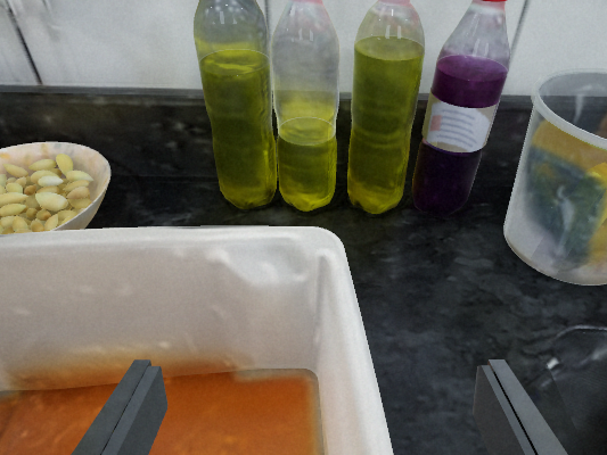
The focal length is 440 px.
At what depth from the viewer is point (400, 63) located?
0.35 m

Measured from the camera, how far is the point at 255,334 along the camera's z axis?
29.6 cm

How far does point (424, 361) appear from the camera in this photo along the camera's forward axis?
0.33 m

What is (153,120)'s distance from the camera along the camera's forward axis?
471mm

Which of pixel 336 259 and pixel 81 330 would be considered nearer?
pixel 336 259

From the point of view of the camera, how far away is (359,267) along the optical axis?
0.41 meters

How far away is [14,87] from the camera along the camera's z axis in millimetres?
466

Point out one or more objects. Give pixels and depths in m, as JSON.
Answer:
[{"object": "purple liquid bottle", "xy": [461, 72], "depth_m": 0.353}, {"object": "yellow detergent bottle", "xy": [254, 178], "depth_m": 0.435}, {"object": "open clear tub", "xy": [582, 168], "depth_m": 0.315}, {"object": "half full yellow bottle", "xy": [304, 160], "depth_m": 0.417}]

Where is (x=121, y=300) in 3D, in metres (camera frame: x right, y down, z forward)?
(-0.110, 0.044, 0.270)

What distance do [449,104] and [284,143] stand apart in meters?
0.15

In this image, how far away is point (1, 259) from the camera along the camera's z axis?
247mm

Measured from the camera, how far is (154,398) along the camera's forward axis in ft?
0.35

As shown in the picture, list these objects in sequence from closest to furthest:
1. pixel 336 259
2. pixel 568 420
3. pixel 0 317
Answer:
1. pixel 336 259
2. pixel 0 317
3. pixel 568 420

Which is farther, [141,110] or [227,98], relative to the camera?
[141,110]

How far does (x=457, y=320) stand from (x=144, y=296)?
0.25 metres

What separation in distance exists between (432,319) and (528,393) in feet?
0.29

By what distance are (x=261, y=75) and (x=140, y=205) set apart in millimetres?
203

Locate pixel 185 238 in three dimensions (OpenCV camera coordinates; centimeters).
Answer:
(-6.8, 0.6, 25.7)
